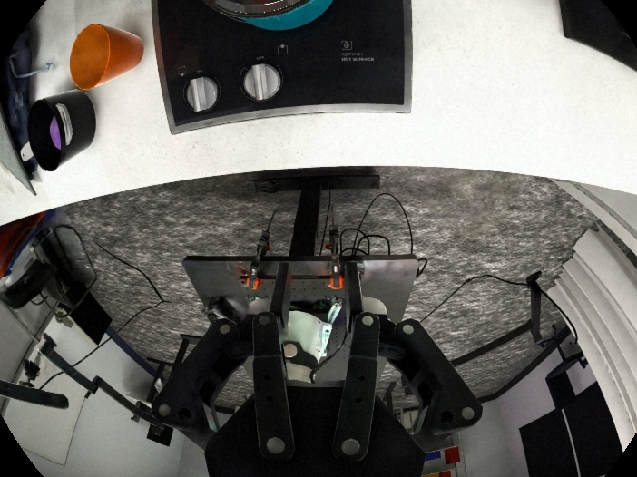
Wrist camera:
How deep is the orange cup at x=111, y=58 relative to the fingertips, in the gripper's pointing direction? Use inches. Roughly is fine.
5in.

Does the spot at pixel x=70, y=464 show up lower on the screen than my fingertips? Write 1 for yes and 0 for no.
1.

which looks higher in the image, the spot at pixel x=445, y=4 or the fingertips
The spot at pixel x=445, y=4.

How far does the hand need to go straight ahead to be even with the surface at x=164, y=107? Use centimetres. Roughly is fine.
19cm.

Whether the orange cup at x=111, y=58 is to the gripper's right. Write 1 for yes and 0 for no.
0

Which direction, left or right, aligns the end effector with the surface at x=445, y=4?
Right.

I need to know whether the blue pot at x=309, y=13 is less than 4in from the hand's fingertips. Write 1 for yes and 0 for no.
0

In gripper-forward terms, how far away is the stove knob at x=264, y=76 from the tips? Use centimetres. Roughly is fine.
17cm.

